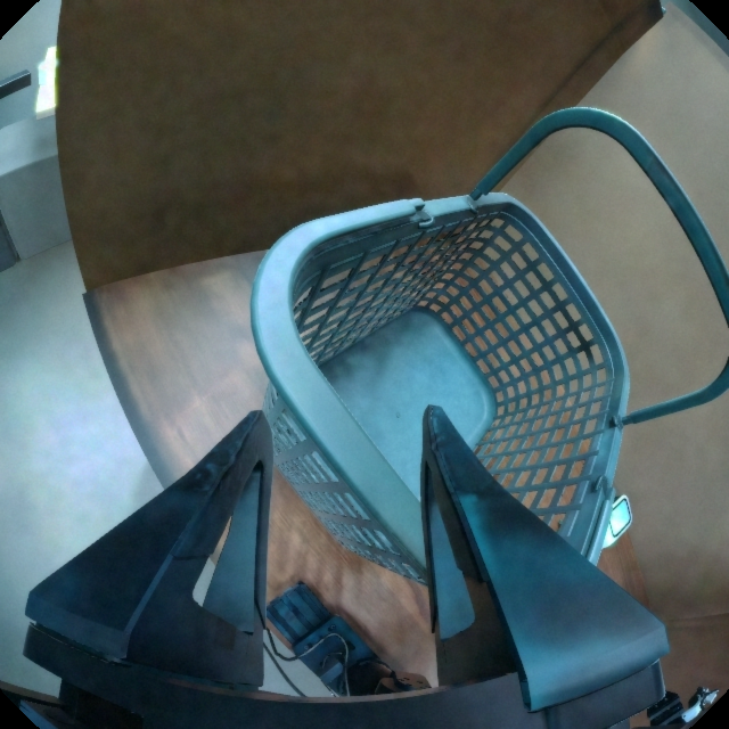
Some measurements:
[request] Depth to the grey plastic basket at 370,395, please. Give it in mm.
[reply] 447
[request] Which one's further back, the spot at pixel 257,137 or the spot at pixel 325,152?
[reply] spot at pixel 325,152
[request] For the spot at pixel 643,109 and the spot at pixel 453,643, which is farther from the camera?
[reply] spot at pixel 643,109
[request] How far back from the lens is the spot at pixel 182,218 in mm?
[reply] 341
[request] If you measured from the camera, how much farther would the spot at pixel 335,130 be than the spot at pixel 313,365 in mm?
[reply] 203
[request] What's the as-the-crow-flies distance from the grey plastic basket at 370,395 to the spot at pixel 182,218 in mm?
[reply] 334
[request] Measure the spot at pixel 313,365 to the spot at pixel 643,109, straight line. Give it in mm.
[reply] 742
